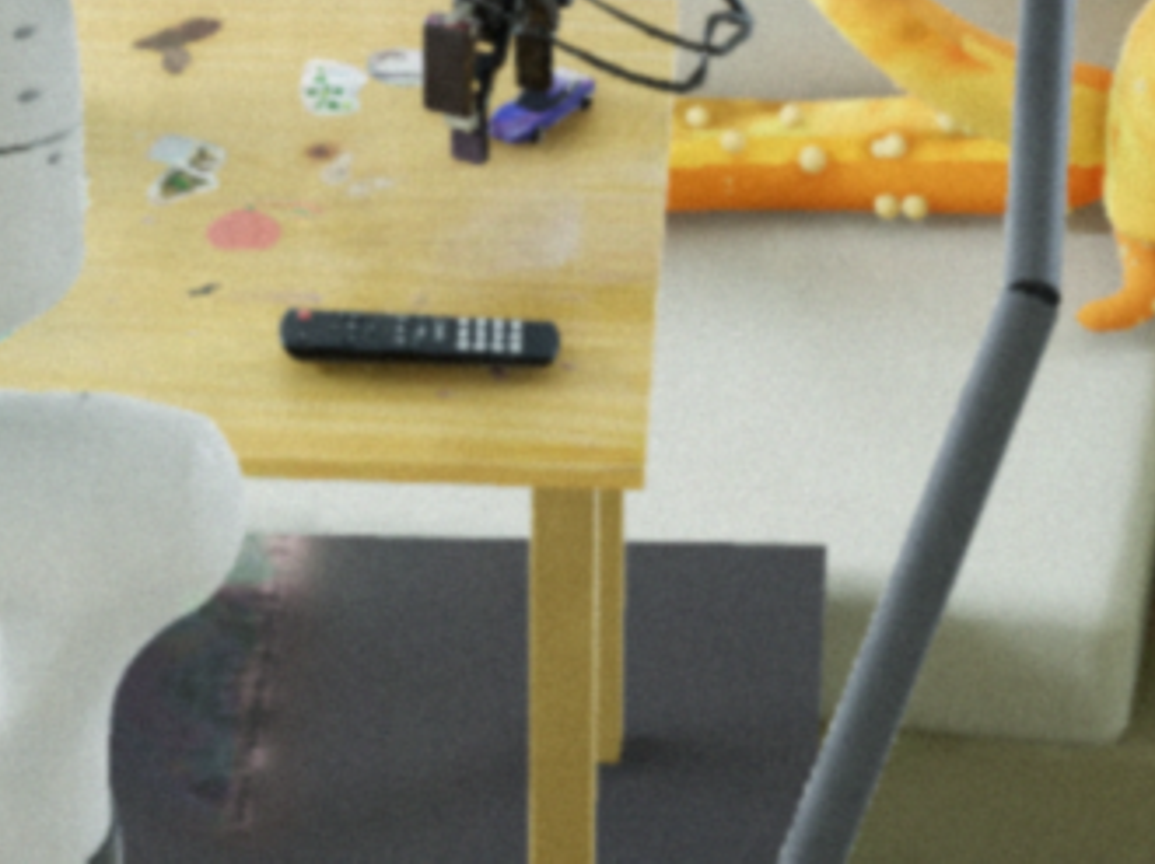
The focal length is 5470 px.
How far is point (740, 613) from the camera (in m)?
3.686
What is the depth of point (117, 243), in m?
3.109
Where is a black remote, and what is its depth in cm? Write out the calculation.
Location: (386, 341)
Endpoints: (280, 335), (559, 339)
Size in the image = √((559 − 280)² + (339 − 335)²) = 279 px
Physical size ≈ 15.3 cm
Depth = focal length × physical size ÷ size in the image = 5470 × 15.3 ÷ 279 = 300.0 cm
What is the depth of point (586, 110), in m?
3.226
